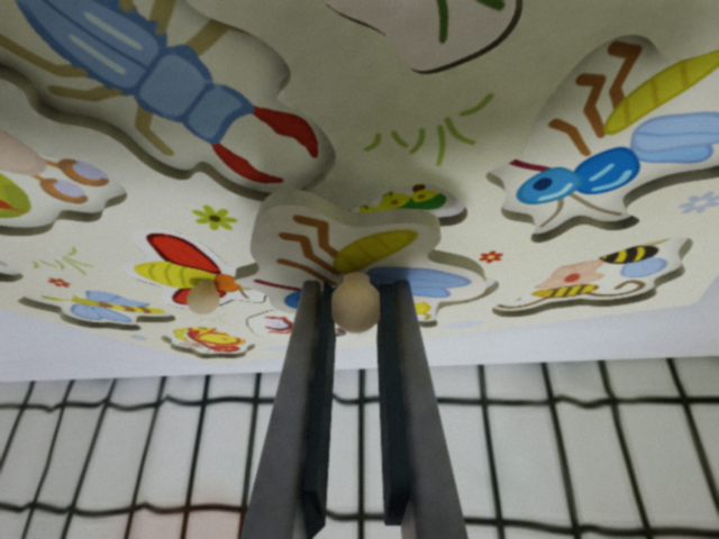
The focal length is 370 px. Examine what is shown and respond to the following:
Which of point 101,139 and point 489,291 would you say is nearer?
point 101,139

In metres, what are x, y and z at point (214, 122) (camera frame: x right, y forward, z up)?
(-0.033, 0.084, 0.033)

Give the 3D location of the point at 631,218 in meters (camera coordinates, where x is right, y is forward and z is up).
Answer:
(0.085, 0.115, 0.016)

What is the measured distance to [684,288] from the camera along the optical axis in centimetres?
15.5

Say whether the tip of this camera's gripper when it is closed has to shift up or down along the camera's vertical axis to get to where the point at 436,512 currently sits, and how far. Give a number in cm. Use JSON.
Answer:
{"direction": "down", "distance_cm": 2.3}

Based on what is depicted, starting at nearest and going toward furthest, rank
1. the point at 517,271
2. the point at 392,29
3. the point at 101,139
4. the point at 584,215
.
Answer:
the point at 392,29, the point at 101,139, the point at 584,215, the point at 517,271

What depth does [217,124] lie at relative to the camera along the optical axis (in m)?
0.084

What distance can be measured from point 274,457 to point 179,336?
20.2 cm

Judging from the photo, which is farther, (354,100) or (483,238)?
(483,238)

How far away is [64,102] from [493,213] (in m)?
0.109

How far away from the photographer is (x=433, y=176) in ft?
0.310

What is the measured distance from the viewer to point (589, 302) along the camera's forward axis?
175 mm

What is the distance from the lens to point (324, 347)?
0.073 metres

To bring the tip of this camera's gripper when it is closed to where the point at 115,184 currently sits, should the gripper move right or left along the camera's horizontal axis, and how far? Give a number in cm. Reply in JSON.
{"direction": "left", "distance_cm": 6.8}

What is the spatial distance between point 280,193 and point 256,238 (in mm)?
13

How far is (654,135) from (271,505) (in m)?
0.110

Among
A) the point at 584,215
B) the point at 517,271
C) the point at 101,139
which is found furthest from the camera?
the point at 517,271

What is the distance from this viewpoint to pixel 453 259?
8.4 cm

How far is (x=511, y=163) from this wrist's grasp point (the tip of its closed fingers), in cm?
5.5

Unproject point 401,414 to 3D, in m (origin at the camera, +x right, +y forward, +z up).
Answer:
(0.007, 0.062, -0.024)

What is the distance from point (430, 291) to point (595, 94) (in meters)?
0.056

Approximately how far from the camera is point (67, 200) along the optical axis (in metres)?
0.109

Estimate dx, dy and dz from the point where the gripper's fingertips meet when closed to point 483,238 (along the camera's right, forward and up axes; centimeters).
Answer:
(4.1, 2.9, 2.1)

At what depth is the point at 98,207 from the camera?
0.112 m

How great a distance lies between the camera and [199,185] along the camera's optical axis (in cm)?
9.8

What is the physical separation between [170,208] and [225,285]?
5.4 cm
